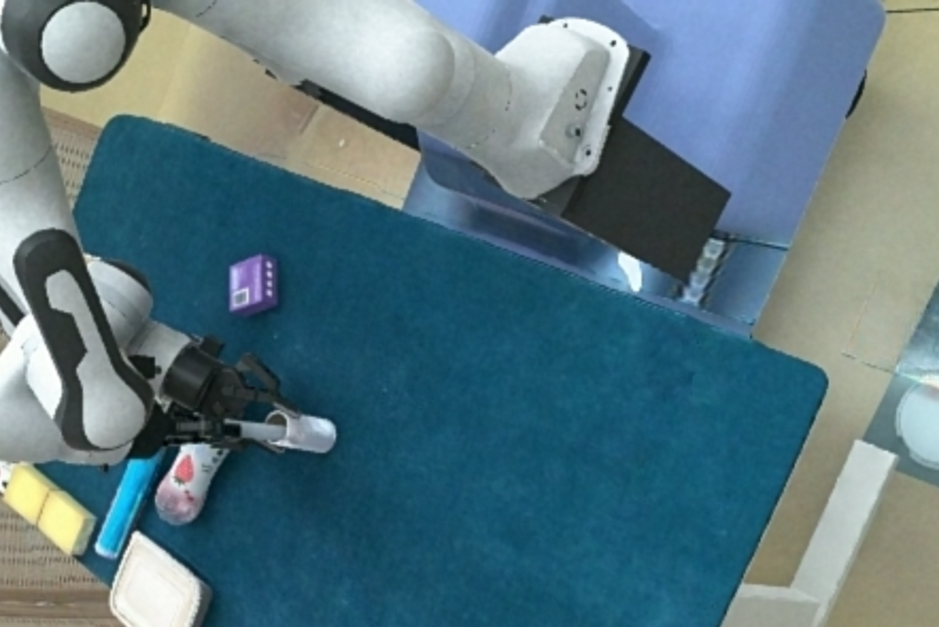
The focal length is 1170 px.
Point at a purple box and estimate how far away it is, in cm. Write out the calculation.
Location: (243, 281)
Endpoints: (252, 257), (252, 314)
Size in pixels = 314 − 257 = 57 px
Physical size ≈ 8.2 cm
Distance from the camera = focal length × physical size / size in pixels = 1170 × 8.2 / 57 = 168.3 cm
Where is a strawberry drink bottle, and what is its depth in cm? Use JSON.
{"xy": [190, 494], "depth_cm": 169.5}
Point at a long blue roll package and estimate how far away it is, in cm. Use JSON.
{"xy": [122, 515], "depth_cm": 180.0}
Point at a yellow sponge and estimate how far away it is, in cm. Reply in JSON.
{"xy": [37, 489], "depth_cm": 197.2}
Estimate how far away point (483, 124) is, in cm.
128.9
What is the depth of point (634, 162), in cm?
146.9
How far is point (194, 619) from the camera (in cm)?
167.7
